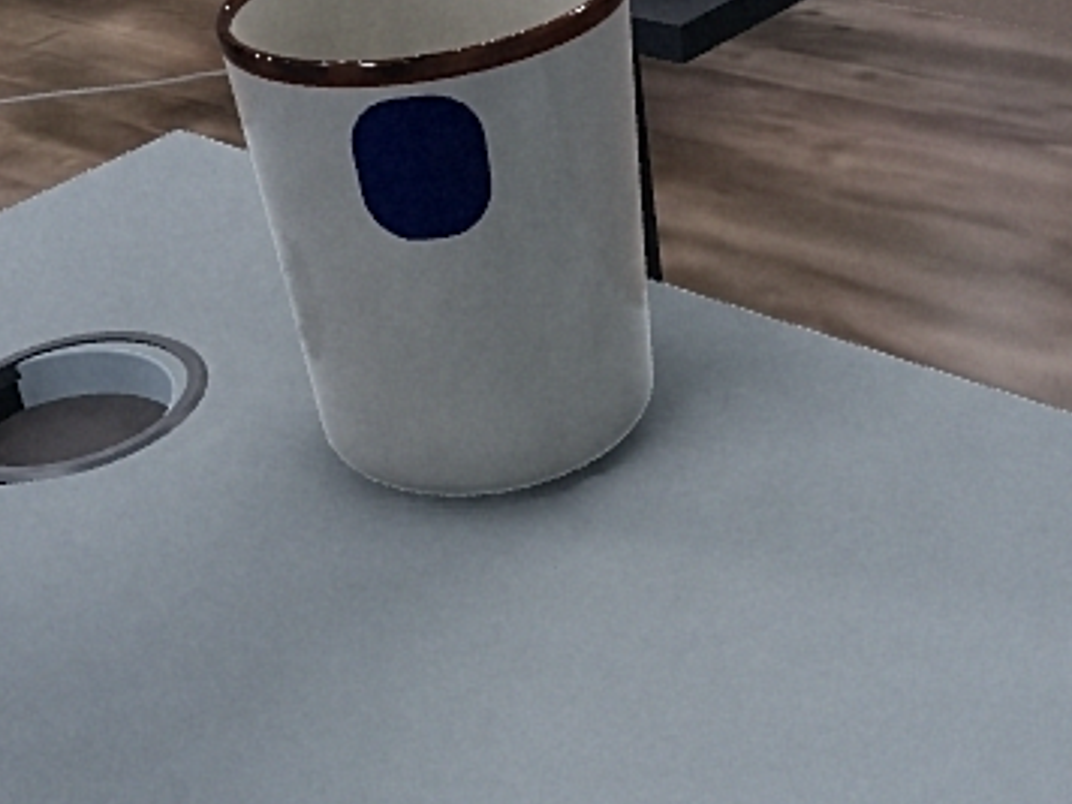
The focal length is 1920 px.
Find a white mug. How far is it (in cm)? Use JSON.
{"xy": [389, 79], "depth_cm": 32.8}
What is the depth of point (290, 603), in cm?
35.8
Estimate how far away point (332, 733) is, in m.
0.325
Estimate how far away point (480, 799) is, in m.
0.306
